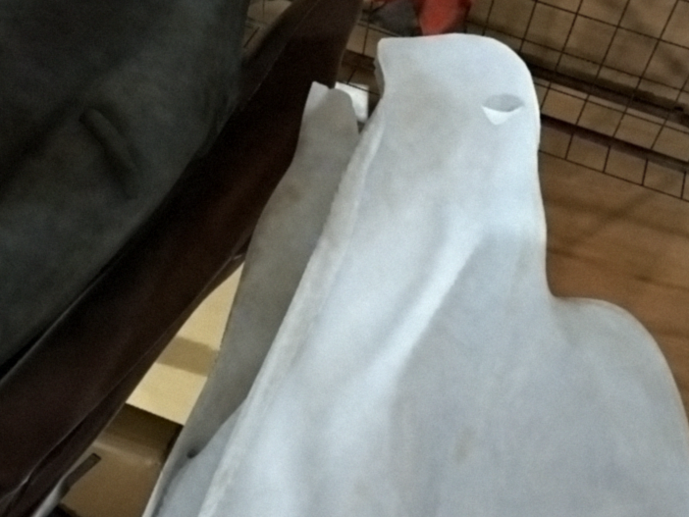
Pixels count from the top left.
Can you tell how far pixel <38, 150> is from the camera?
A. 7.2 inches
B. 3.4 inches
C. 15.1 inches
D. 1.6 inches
C. 15.1 inches
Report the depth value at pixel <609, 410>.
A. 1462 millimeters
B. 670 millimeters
B. 670 millimeters
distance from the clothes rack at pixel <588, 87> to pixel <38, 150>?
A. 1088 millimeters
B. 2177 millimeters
A. 1088 millimeters
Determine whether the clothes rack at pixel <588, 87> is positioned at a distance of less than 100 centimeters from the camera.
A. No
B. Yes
A. No
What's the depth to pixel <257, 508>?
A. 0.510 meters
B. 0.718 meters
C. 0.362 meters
C. 0.362 meters
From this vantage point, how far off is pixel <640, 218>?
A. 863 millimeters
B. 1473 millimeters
B. 1473 millimeters
